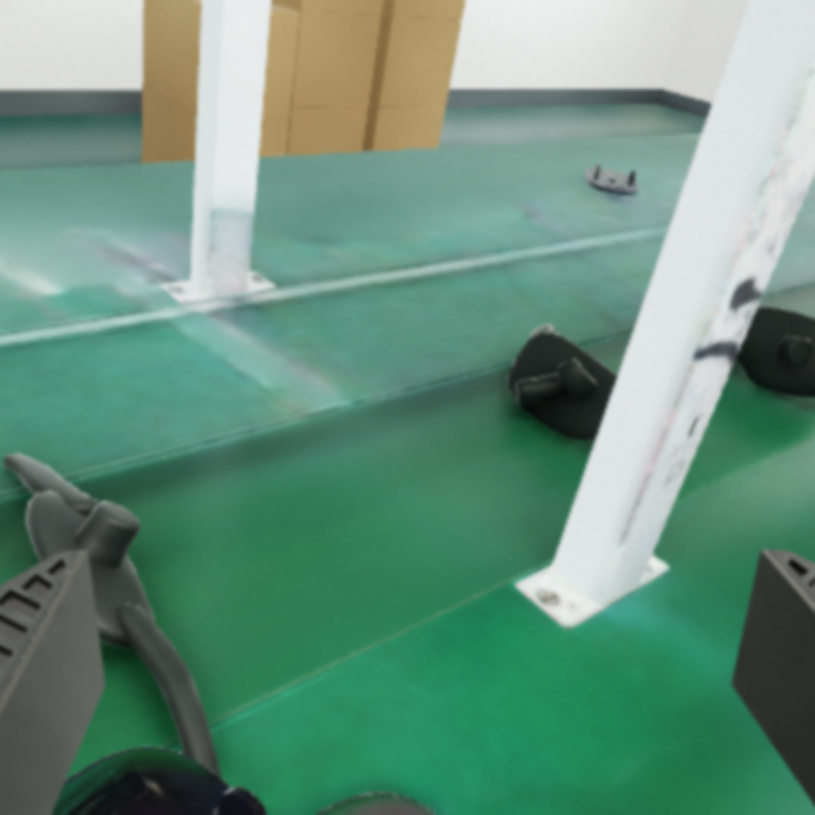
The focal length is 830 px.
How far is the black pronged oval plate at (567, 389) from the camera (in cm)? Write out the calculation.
Physical size ≈ 6.7 cm
Edge pixels: (538, 420), (587, 353)
Size in pixels = √((587 - 538)² + (420 - 353)²) = 83 px
Distance = focal length · physical size / size in pixels = 830 · 6.7 / 83 = 67.0 cm
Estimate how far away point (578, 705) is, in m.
0.436
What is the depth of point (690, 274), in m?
0.403
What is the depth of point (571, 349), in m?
0.690
